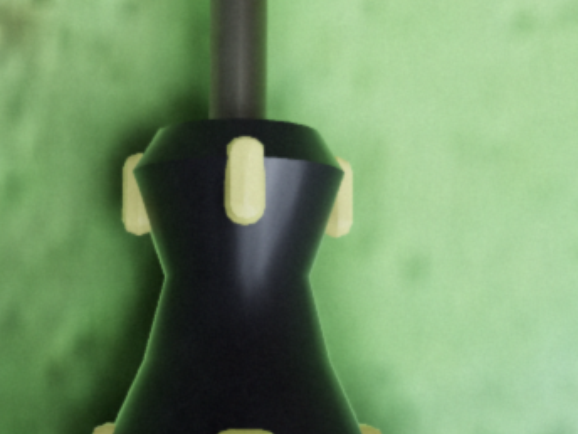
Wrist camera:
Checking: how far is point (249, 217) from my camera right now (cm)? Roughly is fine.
Estimated at 11 cm.

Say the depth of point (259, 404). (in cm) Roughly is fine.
Point (259, 404) sits about 11 cm away.

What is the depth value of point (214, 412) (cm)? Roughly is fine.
Around 11 cm.

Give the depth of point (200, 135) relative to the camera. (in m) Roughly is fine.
0.11 m.

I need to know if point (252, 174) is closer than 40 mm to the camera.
No.

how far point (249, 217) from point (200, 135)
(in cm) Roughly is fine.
It's about 1 cm.

